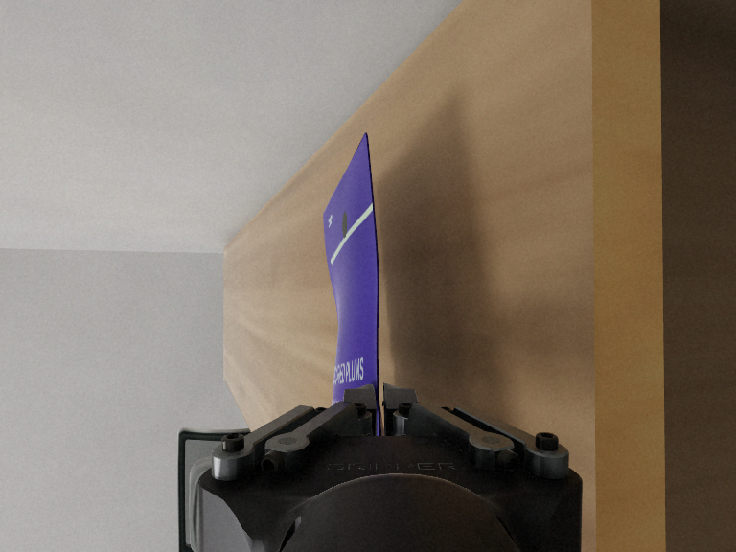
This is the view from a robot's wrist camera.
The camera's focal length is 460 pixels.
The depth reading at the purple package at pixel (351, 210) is 270 mm.
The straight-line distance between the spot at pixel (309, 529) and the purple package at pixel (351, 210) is 208 mm.
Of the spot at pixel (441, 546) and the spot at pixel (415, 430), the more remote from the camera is the spot at pixel (415, 430).
